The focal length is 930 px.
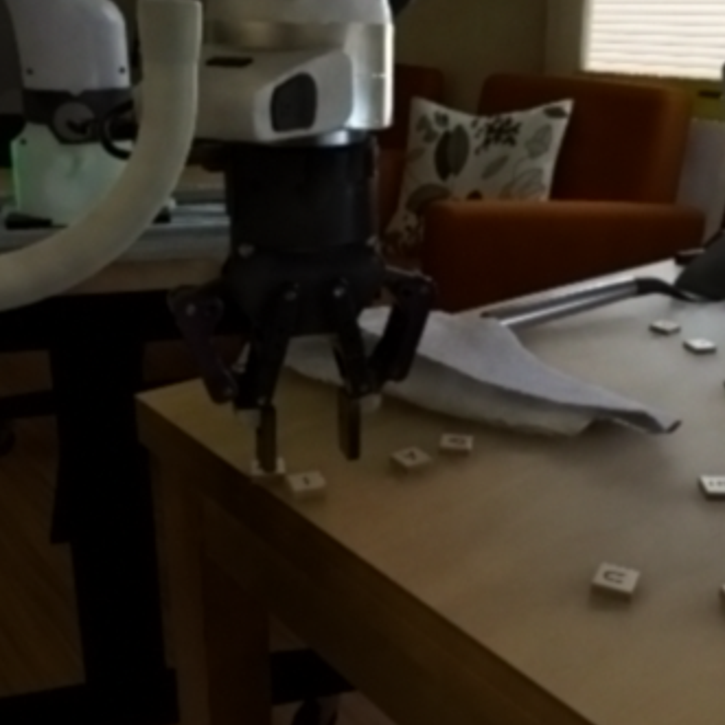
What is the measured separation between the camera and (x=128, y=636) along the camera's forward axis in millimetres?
1205

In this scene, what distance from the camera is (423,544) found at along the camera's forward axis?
47.6 cm

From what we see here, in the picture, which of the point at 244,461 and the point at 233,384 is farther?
the point at 244,461

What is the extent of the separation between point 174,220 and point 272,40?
2.231 ft

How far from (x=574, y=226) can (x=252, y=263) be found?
4.355 ft

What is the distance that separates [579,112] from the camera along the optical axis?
198.6cm

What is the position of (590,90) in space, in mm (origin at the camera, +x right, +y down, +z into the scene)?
(492, -587, 1968)

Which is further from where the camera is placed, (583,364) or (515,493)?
(583,364)

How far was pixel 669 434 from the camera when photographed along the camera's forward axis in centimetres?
59.3

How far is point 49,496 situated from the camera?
2.061 m

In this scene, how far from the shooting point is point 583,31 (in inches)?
85.14

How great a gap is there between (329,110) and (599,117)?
1.672 meters

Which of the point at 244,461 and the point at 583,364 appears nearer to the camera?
the point at 244,461

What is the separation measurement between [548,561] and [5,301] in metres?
0.294

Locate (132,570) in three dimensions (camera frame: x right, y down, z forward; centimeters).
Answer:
(-28.0, 25.3, 117.3)

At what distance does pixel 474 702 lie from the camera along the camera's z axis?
1.361 feet

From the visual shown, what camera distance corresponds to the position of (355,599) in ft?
1.567

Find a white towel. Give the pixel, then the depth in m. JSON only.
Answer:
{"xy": [511, 393], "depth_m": 0.630}
